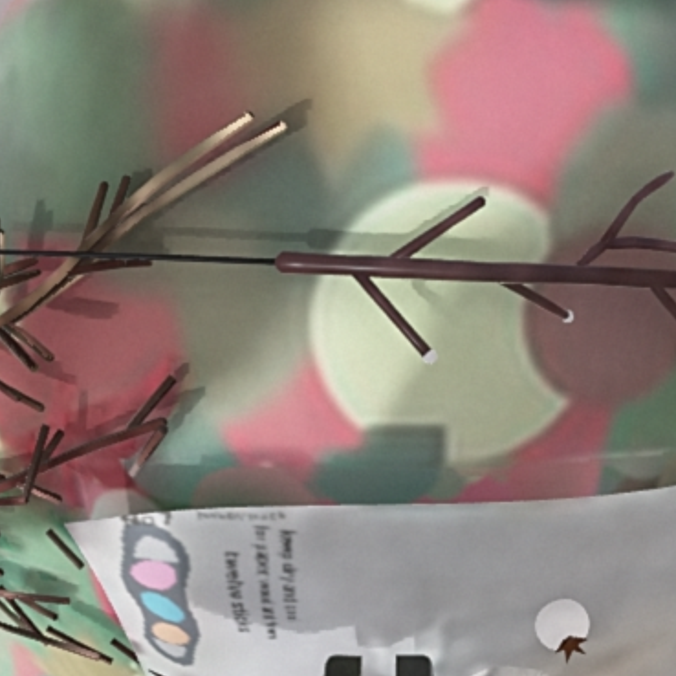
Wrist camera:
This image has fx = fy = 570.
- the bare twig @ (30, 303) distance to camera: 10.3 centimetres
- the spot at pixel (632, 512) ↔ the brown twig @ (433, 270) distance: 6.7 centimetres
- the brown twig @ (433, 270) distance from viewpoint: 9.5 centimetres
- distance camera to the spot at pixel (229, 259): 9.8 centimetres
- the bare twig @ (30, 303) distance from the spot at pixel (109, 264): 2.0 centimetres
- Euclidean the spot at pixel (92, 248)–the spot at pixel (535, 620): 12.4 centimetres
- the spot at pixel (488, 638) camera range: 11.7 centimetres
